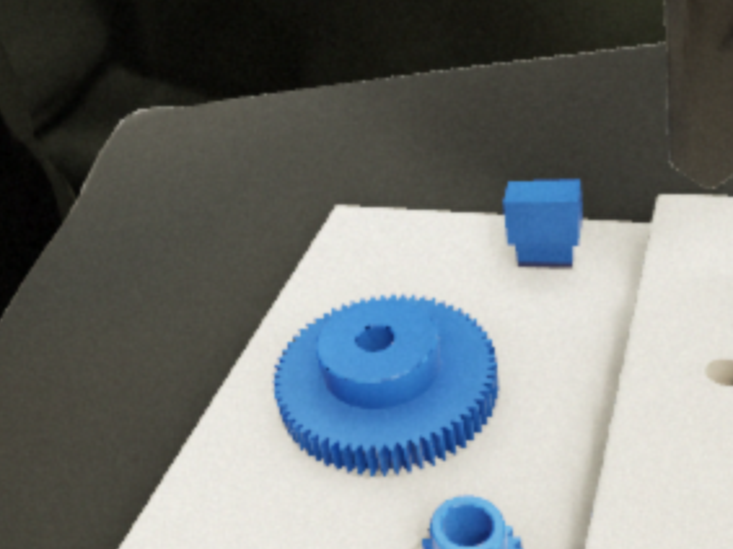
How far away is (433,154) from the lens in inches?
14.36

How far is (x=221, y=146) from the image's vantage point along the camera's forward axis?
1.307ft

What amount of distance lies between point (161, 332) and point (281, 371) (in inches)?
2.69

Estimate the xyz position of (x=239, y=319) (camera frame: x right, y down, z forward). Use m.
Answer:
(-0.045, 0.016, 0.300)

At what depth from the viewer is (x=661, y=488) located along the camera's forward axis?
0.657 feet

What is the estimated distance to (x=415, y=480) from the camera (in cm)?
22.7

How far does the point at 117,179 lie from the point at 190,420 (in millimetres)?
161

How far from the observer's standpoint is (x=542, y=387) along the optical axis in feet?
0.81

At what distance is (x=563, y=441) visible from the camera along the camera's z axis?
0.758ft

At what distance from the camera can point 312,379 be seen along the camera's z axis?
0.811ft

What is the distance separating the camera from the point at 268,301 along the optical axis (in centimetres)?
30.6

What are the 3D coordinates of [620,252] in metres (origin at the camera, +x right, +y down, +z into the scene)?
(0.077, -0.007, 0.286)

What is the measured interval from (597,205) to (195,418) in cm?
15.8

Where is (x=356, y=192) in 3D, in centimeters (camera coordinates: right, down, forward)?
(-0.5, -3.3, 35.2)

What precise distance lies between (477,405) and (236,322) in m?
0.10

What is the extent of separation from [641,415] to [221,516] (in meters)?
0.11

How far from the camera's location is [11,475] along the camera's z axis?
0.25m

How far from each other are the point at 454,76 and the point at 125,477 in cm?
24.8
